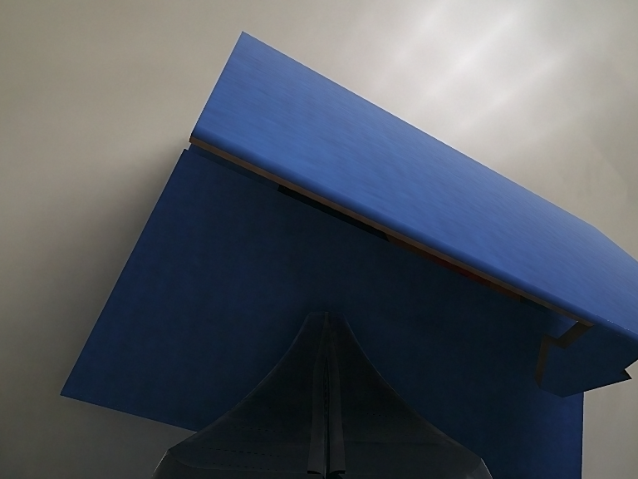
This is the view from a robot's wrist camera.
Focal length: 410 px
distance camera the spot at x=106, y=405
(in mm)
102 mm

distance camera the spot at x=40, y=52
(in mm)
179 mm

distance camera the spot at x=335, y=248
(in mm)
137 mm

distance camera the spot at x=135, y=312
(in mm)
109 mm

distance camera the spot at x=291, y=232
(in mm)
132 mm

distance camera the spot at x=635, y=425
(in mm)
251 mm

